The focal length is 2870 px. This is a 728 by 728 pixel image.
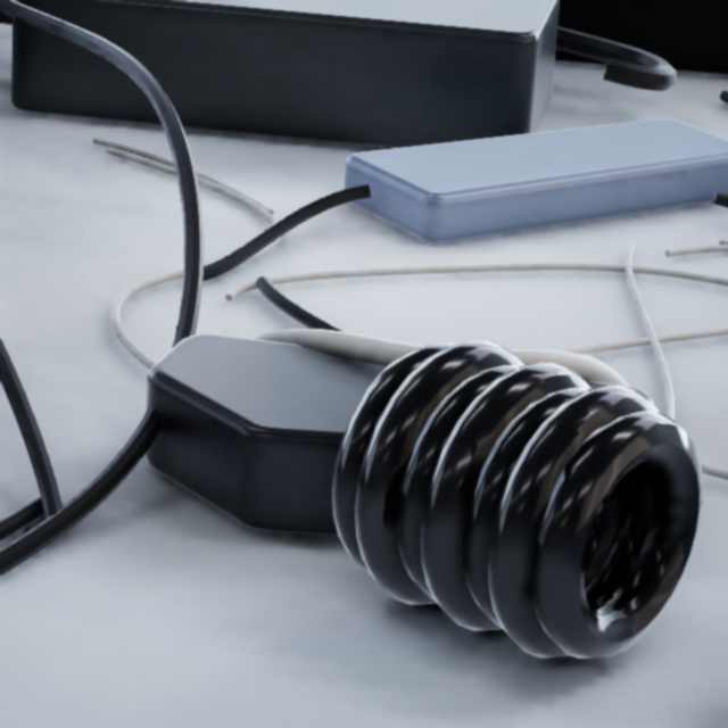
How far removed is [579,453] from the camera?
1.934 ft

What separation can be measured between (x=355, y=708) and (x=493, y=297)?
0.26m

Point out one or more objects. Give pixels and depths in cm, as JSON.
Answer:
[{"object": "black cables", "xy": [184, 155], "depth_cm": 78.2}, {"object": "black coil", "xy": [528, 537], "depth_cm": 58.7}, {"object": "blue-grey hub", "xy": [685, 157], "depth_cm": 92.6}]

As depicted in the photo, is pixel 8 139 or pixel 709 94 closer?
pixel 8 139

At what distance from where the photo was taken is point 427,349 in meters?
0.63

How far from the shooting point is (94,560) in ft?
2.14

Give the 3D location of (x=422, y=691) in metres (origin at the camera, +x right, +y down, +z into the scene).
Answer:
(0.012, 0.069, 0.601)

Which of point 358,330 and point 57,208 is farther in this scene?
point 57,208

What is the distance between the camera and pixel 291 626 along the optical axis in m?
0.63

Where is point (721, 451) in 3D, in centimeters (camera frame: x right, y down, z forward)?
(9.2, 2.2, 73.5)

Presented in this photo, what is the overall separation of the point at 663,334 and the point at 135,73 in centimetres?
17.0

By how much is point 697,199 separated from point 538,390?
334 millimetres

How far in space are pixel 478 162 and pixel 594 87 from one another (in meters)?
0.17

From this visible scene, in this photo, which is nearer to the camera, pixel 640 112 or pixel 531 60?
pixel 531 60

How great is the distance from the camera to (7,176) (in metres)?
0.92

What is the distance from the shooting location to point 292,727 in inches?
22.93

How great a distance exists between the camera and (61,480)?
69.3 centimetres

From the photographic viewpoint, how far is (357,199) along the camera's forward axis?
0.89m
